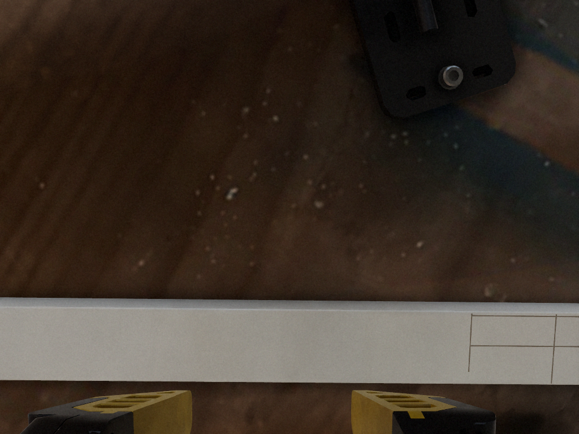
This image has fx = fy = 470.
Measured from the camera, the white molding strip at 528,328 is 25 centimeters away.
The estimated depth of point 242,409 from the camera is 27 centimeters.
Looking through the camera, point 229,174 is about 26 centimeters away.
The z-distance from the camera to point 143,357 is 25 centimeters.
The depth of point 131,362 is 25 centimeters.
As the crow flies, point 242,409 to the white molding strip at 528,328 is 16 centimeters.
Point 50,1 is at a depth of 25 centimeters.
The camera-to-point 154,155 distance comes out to 25 centimeters.
